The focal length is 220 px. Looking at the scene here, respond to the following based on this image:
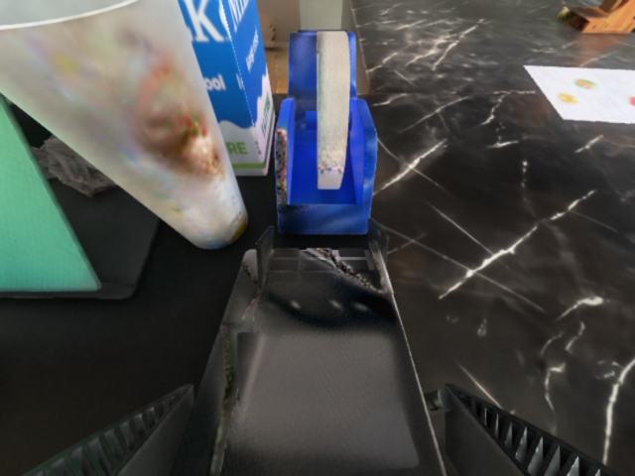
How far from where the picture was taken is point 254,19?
0.165 meters

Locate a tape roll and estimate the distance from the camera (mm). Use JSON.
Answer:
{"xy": [334, 105], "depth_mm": 104}

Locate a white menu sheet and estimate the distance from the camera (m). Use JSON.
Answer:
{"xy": [616, 91], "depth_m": 0.462}

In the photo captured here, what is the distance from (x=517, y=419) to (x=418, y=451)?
34mm

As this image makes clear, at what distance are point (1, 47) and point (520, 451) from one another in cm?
16.9

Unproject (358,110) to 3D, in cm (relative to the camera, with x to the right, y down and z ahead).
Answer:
(2.5, -7.6, 13.4)

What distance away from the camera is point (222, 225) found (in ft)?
0.480

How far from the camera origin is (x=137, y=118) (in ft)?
0.250

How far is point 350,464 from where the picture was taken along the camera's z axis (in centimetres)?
6.3

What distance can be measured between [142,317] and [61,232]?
64 millimetres

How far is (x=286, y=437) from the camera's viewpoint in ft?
0.223

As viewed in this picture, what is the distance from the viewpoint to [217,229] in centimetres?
14.6

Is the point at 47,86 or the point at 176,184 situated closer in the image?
the point at 47,86

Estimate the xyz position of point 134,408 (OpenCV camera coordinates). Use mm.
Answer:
(-98, 91, 120)

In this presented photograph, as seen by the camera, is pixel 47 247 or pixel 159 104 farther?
pixel 47 247

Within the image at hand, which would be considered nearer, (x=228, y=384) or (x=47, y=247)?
(x=228, y=384)

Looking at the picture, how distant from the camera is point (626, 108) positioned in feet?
1.418

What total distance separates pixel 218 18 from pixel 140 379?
0.646ft

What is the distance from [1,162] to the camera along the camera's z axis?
10.3cm
